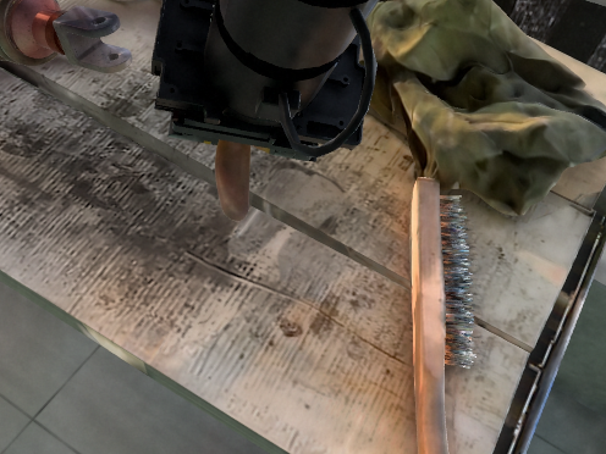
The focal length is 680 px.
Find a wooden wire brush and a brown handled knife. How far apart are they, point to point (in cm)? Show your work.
Wooden wire brush: pixel (422, 215), depth ≈ 47.0 cm
Brown handled knife: pixel (229, 160), depth ≈ 38.4 cm
Offset in the image plane ≈ 12.8 cm
Depth offset = 47.0 - 38.4 = 8.6 cm
Straight-line distance = √(offset in the image plane² + depth offset²) = √(12.8² + 8.6²) = 15.4 cm
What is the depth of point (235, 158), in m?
0.387
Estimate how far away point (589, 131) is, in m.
0.478
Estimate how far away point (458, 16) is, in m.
0.480
